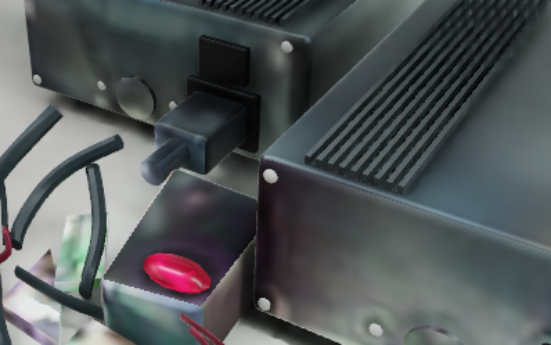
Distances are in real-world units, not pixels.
Query: How far off is the spot at (20, 245) from the spot at (170, 331)? Use a full sentence.
Result: The distance from the spot at (170, 331) to the spot at (20, 245) is 5.8 cm.
Query: How far off is the spot at (123, 117) from the spot at (100, 144)? Use a full sentence.
Result: The distance from the spot at (100, 144) to the spot at (123, 117) is 9.6 cm.
Query: How far off is the spot at (112, 169) from the spot at (418, 338)? Use a full sentence.
Result: The distance from the spot at (418, 338) to the spot at (112, 169) is 14.9 cm.
Query: Is it the spot at (20, 245) or the spot at (2, 110) that's closer to the camera? Use a full sentence.
Result: Depth-wise, of the spot at (20, 245) and the spot at (2, 110), the nearer is the spot at (20, 245).
